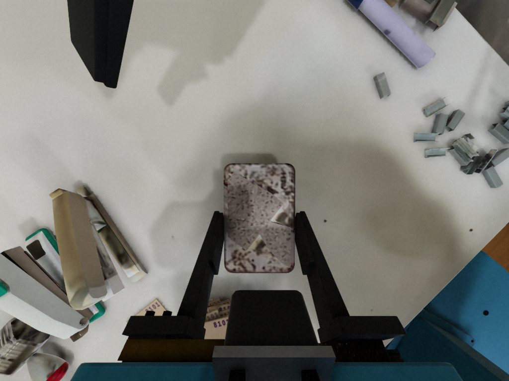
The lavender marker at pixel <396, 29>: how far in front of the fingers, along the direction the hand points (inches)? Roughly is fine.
6in
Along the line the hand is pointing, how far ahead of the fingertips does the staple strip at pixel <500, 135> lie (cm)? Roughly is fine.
9cm
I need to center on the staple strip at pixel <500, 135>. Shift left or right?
right
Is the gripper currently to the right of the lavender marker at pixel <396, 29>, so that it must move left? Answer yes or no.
no
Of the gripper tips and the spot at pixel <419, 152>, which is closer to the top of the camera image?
the spot at pixel <419, 152>
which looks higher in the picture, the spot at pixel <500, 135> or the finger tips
the spot at pixel <500, 135>
